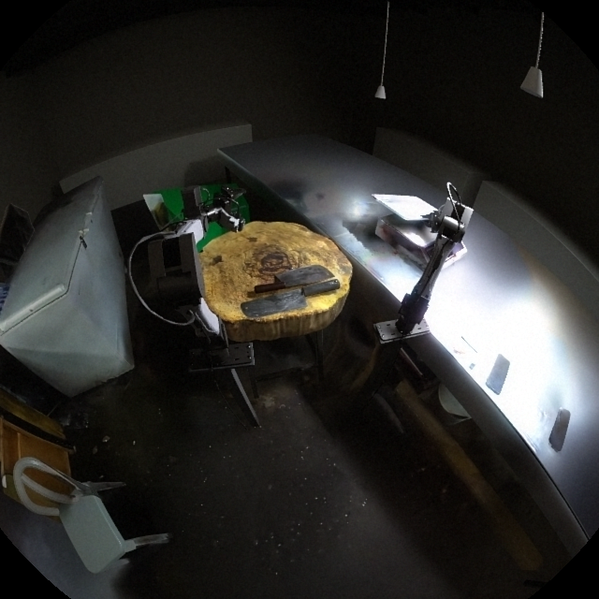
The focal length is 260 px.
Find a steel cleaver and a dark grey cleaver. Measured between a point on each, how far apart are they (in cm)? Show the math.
Steel cleaver: at (308, 277), depth ≈ 100.9 cm
Dark grey cleaver: at (297, 302), depth ≈ 91.9 cm
Difference in the image plane ≈ 10.6 cm
Depth difference = 100.9 - 91.9 = 9.0 cm
Straight-line distance = √(difference in the image plane² + depth difference²) = √(10.6² + 9.0²) = 13.9 cm
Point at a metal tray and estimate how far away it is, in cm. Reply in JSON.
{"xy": [410, 210], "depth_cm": 110.0}
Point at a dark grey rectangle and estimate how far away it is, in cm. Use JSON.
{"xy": [562, 413], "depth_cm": 56.7}
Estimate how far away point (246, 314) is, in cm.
88.6
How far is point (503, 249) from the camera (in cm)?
125.4
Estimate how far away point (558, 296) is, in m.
1.000
